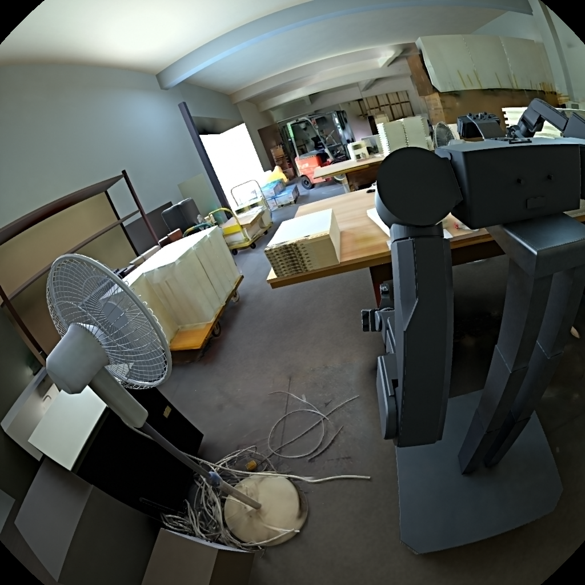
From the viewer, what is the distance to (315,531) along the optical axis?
0.799m

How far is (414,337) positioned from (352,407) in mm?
1143

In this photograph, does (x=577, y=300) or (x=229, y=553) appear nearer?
(x=577, y=300)

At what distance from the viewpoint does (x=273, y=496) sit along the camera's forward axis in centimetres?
96.9

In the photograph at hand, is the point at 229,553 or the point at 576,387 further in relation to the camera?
the point at 576,387

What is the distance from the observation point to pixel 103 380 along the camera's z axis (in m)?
0.491

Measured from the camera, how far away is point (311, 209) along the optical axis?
1.894 meters

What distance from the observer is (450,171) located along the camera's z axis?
30.4 cm

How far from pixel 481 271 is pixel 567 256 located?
200.4 cm

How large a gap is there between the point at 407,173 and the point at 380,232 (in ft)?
2.756

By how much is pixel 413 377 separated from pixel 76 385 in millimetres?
644

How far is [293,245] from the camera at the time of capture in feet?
3.206

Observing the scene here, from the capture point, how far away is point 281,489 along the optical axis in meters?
1.000

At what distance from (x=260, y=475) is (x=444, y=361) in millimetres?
1172

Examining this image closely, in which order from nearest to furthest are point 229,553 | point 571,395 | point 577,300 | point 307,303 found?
point 577,300 → point 229,553 → point 571,395 → point 307,303

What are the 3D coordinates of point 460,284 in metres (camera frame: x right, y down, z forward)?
(1.319, -0.061, 1.792)

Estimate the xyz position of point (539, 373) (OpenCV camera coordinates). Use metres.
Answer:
(0.495, 0.163, 0.346)

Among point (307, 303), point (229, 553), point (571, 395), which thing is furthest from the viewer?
point (307, 303)

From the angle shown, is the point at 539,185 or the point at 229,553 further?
the point at 229,553

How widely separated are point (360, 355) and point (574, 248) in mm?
1492

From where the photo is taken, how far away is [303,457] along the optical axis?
115.0 centimetres

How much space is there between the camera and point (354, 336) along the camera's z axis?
1788 mm

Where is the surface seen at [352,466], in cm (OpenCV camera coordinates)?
(28.1, 81.2, 102.7)
